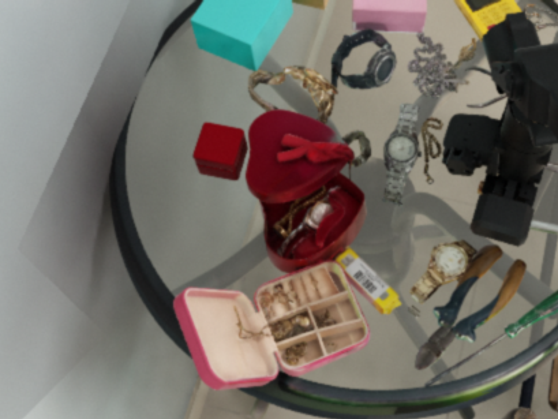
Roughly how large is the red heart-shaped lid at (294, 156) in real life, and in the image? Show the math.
Actual span ≈ 12.6 cm
Opposite edges: (249, 156), (354, 156)
Span in pixels = 354 − 249 = 105 px
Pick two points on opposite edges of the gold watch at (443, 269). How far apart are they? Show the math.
Actual span ≈ 8.6 cm
Opposite edges: (426, 300), (460, 240)
Span in pixels = √((460 − 426)² + (300 − 240)²) = 69 px
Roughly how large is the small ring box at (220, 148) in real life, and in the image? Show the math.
Actual span ≈ 6.5 cm
Opposite edges: (215, 177), (225, 125)
Span in pixels = √((225 − 215)² + (177 − 125)²) = 53 px
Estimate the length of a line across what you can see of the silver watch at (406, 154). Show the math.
Actual span ≈ 4.7 cm
Opposite edges: (383, 154), (421, 155)
Span in pixels = √((421 − 383)² + (155 − 154)²) = 38 px
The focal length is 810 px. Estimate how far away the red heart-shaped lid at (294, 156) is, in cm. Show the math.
Distance = focal length × actual span ÷ span in pixels = 810 × 12.6 ÷ 105 = 97.2 cm
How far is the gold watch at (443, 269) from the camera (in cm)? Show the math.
Distance = focal length × actual span ÷ span in pixels = 810 × 8.6 ÷ 69 = 101.0 cm
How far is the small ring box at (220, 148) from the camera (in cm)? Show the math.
Distance = focal length × actual span ÷ span in pixels = 810 × 6.5 ÷ 53 = 99.3 cm
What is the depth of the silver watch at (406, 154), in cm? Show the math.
Distance = focal length × actual span ÷ span in pixels = 810 × 4.7 ÷ 38 = 100.2 cm
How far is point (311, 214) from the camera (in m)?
0.961
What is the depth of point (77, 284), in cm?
100.5
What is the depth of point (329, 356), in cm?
90.1
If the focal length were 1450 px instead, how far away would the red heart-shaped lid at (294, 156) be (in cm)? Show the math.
Distance = focal length × actual span ÷ span in pixels = 1450 × 12.6 ÷ 105 = 174.0 cm
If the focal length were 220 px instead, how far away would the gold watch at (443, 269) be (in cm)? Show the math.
Distance = focal length × actual span ÷ span in pixels = 220 × 8.6 ÷ 69 = 27.4 cm
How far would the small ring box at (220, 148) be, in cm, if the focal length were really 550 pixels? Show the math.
Distance = focal length × actual span ÷ span in pixels = 550 × 6.5 ÷ 53 = 67.5 cm
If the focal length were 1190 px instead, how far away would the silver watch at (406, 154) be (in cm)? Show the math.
Distance = focal length × actual span ÷ span in pixels = 1190 × 4.7 ÷ 38 = 147.2 cm
